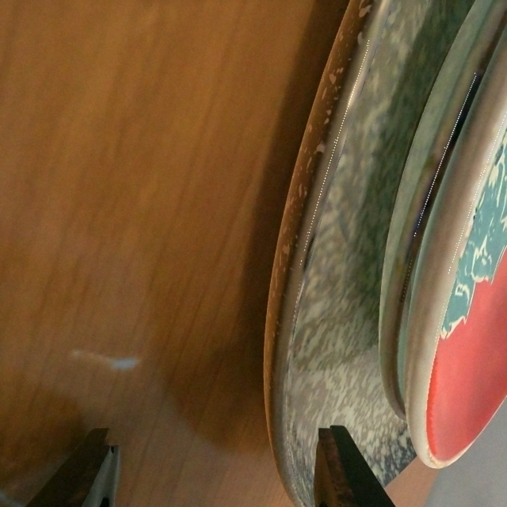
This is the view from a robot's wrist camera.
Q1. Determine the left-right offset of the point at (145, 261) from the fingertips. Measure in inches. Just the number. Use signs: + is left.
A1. 0.5

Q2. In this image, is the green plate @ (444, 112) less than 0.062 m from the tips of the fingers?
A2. no

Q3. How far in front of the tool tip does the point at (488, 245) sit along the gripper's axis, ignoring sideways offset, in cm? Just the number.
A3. 10.6

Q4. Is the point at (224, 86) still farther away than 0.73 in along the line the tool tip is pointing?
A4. yes

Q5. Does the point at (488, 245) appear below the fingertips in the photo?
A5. no

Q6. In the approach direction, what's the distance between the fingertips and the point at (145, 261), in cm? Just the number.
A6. 1.9

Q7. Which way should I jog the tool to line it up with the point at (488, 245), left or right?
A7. right

